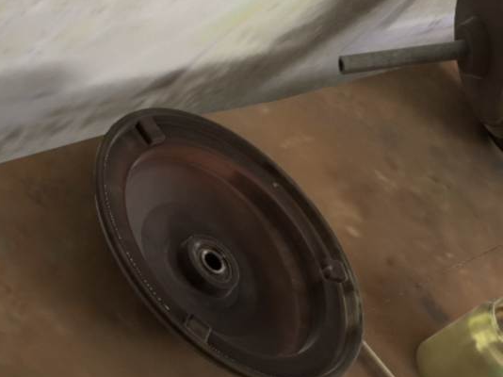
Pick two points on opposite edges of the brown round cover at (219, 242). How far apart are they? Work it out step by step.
Actual span ≈ 22.2 cm
Opposite edges: (107, 130), (347, 371)
Span in pixels = sqrt((347 - 107)^2 + (371 - 130)^2) = 340 px
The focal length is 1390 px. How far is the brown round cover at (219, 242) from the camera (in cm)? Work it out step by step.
Distance from the camera = focal length * actual span / span in pixels = 1390 * 22.2 / 340 = 90.8 cm
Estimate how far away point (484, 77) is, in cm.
124.0
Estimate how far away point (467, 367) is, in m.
1.016
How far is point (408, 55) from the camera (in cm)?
122.8
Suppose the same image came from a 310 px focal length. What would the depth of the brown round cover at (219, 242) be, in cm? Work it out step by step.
Distance from the camera = focal length * actual span / span in pixels = 310 * 22.2 / 340 = 20.2 cm
